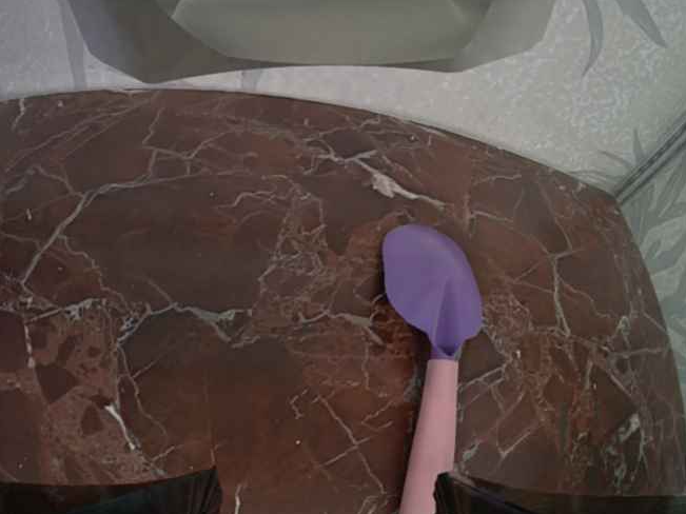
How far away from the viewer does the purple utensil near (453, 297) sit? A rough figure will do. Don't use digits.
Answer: nineteen centimetres
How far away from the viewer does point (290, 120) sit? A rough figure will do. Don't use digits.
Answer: twenty-seven centimetres
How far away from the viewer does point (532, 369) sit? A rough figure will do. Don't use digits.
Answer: twenty-one centimetres
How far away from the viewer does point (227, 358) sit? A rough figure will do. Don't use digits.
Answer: sixteen centimetres
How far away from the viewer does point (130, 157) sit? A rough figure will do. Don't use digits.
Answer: twenty-one centimetres
